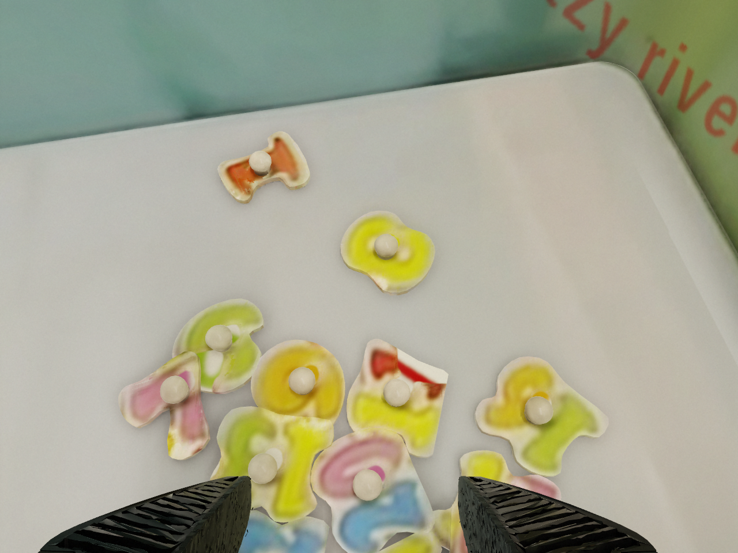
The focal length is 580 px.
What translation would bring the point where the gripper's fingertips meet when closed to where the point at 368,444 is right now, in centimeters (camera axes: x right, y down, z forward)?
(0.4, 1.3, 8.4)

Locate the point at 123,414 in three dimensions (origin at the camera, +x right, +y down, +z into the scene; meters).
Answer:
(-0.105, 0.059, 0.249)

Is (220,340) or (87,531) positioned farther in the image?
(220,340)

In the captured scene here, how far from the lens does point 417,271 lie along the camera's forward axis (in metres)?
0.282

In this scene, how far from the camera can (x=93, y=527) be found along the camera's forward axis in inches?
4.50

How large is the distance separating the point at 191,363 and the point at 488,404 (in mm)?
131

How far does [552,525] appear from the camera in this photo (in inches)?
4.55

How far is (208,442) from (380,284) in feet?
0.342

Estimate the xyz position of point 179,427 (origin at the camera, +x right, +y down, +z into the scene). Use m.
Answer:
(-0.080, 0.064, 0.245)

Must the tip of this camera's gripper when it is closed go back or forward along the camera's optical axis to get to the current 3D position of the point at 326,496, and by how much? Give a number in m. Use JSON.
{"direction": "forward", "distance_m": 0.075}

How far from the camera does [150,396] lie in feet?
0.825

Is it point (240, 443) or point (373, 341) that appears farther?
point (373, 341)

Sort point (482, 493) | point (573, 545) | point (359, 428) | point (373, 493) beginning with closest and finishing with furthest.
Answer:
point (573, 545) → point (482, 493) → point (373, 493) → point (359, 428)

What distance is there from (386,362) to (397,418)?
0.084 feet

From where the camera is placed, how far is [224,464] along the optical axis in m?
0.238

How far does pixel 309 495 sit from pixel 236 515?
0.098 metres

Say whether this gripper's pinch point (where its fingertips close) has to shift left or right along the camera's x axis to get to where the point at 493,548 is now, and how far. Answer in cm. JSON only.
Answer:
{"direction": "right", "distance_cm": 2.9}

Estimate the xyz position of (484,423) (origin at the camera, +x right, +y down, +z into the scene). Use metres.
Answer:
(0.049, 0.063, 0.248)

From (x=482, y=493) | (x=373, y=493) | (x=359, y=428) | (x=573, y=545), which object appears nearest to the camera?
(x=573, y=545)

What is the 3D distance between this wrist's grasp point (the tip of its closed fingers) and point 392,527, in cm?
8.2

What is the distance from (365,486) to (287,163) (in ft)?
0.562

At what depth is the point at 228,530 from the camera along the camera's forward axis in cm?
13.3

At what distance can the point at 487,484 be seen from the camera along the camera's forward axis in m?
0.142

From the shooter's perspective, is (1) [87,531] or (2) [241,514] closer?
(1) [87,531]

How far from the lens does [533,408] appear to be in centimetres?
24.1

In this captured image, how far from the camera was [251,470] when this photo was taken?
22.8 cm
